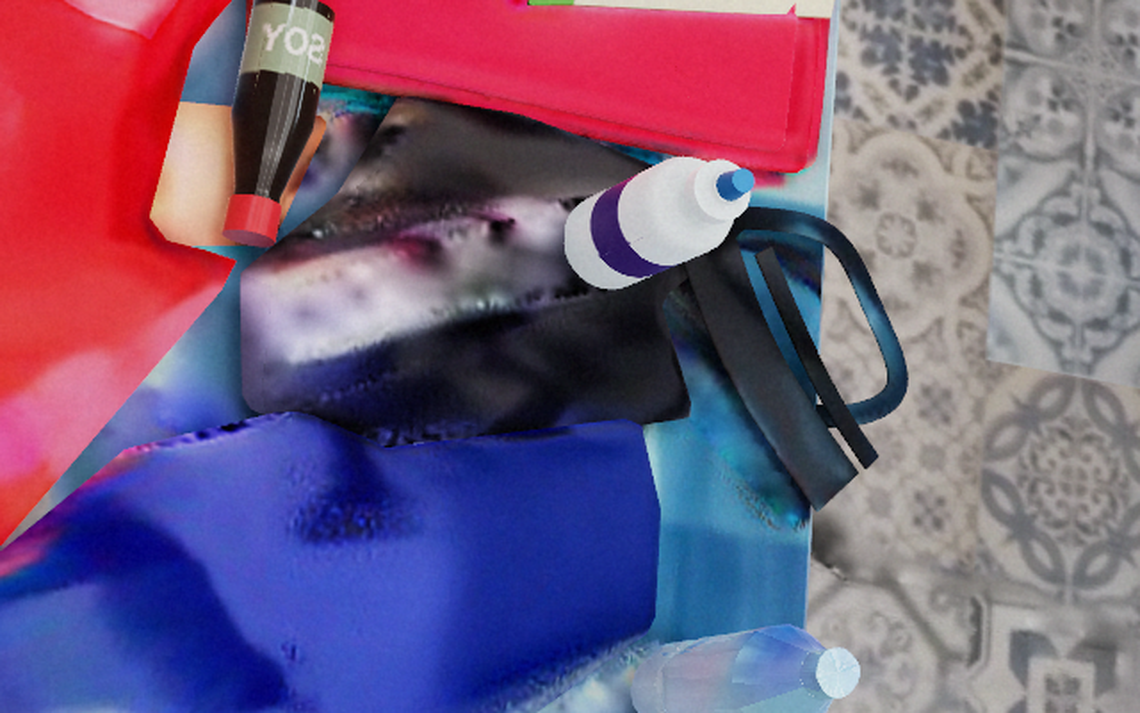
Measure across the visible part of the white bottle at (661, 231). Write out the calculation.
Real size ~ 5.8 cm
Edge pixels: (637, 174), (676, 265)
Size in pixels = sqrt((676 - 637)**2 + (265 - 174)**2) = 99 px
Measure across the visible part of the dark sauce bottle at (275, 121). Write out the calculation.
Real size ~ 4.9 cm
Edge pixels: (231, 112), (313, 129)
Size in pixels = sqrt((313 - 231)**2 + (129 - 112)**2) = 84 px
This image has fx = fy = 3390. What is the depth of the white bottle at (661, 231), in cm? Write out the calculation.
Depth = focal length * real size / size in pixels = 3390 * 5.8 / 99 = 198.6 cm
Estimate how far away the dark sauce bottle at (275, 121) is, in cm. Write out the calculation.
Depth = focal length * real size / size in pixels = 3390 * 4.9 / 84 = 197.8 cm
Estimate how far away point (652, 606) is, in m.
2.05
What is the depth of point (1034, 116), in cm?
311.7
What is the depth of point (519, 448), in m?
2.03
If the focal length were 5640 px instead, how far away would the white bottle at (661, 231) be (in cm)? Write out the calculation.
Depth = focal length * real size / size in pixels = 5640 * 5.8 / 99 = 330.4 cm
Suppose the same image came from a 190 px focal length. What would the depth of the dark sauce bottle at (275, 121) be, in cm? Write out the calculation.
Depth = focal length * real size / size in pixels = 190 * 4.9 / 84 = 11.1 cm
